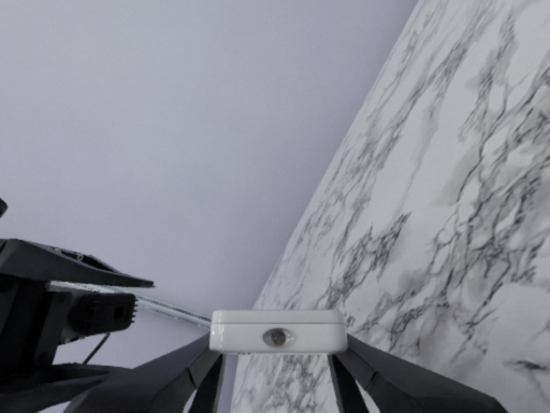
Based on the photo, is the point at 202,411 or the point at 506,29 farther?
the point at 506,29

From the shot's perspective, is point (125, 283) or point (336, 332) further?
point (125, 283)

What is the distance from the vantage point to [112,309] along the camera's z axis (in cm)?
22.8

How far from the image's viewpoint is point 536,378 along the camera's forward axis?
0.355ft

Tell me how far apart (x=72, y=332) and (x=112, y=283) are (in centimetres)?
12.3

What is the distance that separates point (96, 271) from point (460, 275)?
0.788ft

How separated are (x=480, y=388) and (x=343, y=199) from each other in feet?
0.93

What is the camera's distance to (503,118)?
0.18 meters

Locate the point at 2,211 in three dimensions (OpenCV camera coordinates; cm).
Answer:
(-24.5, 0.4, 21.2)

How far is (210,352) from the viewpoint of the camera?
93 mm

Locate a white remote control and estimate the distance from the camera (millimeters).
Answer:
(320, 339), 88 millimeters

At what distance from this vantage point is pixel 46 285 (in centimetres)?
18.4

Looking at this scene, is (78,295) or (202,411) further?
(78,295)

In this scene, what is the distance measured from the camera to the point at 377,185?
305 millimetres

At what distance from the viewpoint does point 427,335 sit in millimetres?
165

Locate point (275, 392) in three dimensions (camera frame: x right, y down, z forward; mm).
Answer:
(1, 270, 343)

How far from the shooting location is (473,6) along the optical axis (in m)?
0.27

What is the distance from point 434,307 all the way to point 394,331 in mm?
41
